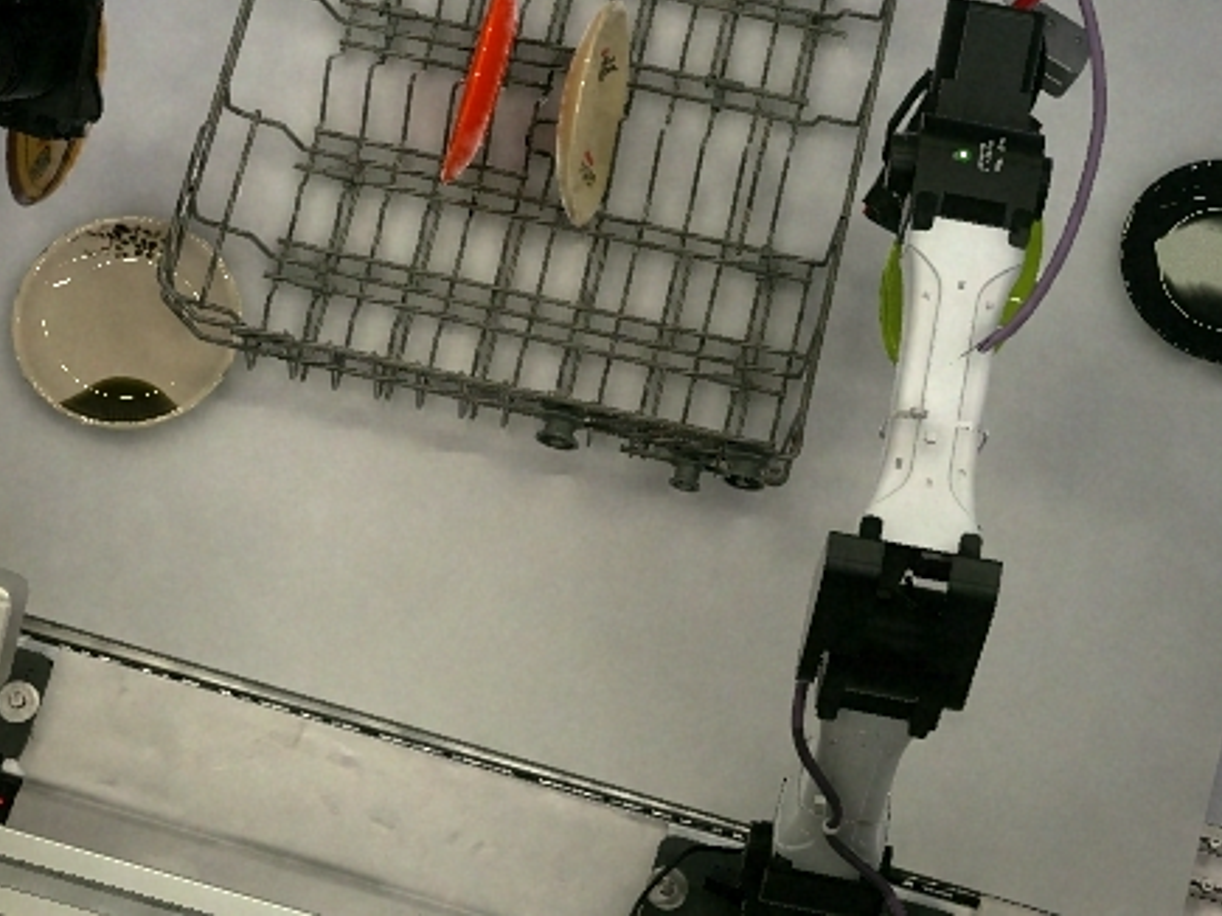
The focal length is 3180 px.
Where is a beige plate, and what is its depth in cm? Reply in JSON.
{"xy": [596, 96], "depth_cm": 217.7}
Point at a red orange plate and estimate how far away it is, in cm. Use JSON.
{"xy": [470, 139], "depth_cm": 208.2}
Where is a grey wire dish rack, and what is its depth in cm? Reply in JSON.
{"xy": [563, 417], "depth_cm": 203.6}
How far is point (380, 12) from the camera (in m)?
2.215
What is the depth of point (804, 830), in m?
1.841
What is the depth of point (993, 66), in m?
1.734
